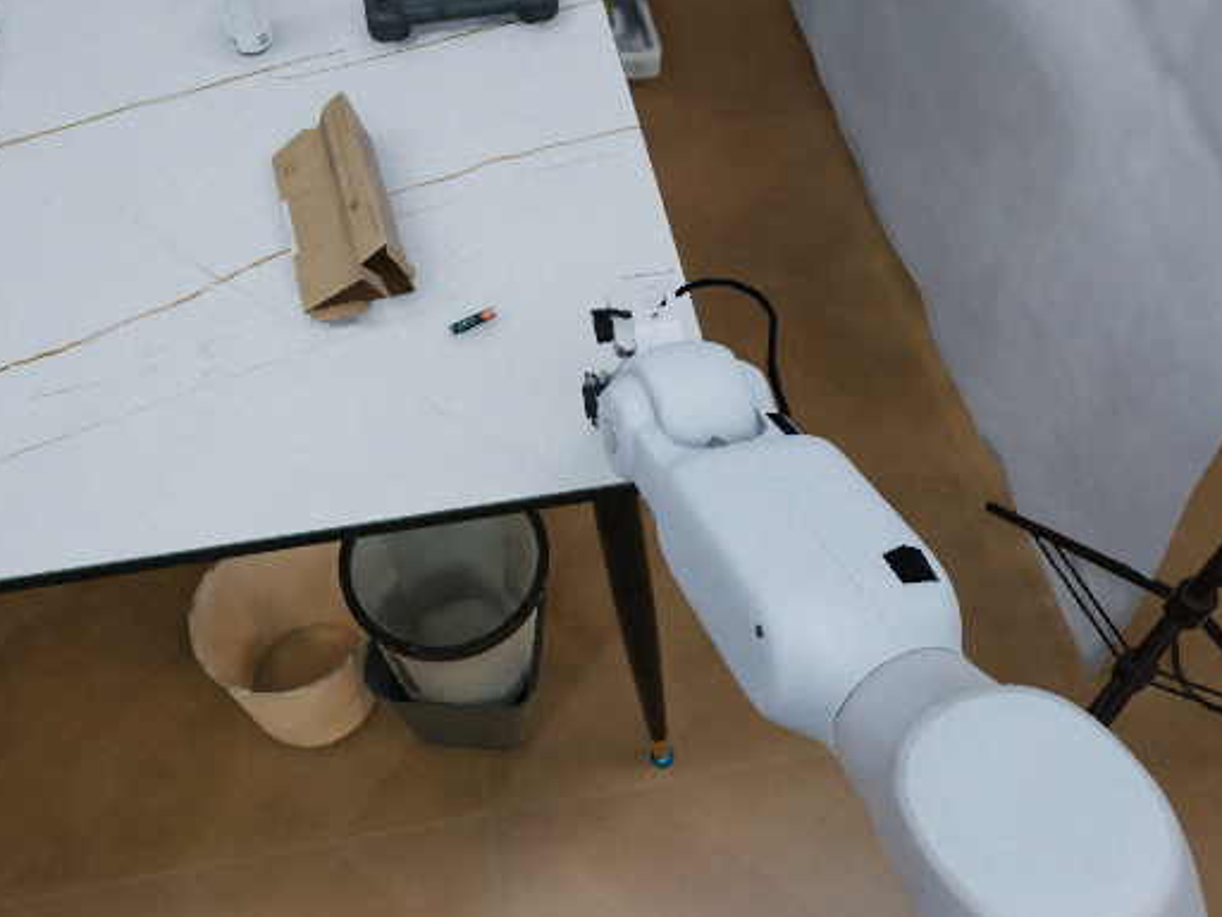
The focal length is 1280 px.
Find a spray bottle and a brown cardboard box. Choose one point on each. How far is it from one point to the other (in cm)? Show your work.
Spray bottle: at (247, 8), depth ≈ 133.0 cm
Brown cardboard box: at (340, 223), depth ≈ 118.5 cm
Offset across the image ≈ 26.7 cm
Depth offset = 133.0 − 118.5 = 14.5 cm
Straight-line distance = √(offset across the image² + depth offset²) = √(26.7² + 14.5²) = 30.4 cm
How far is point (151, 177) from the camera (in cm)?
127.3
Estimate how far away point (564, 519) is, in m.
1.892
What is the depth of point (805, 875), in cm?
159.1
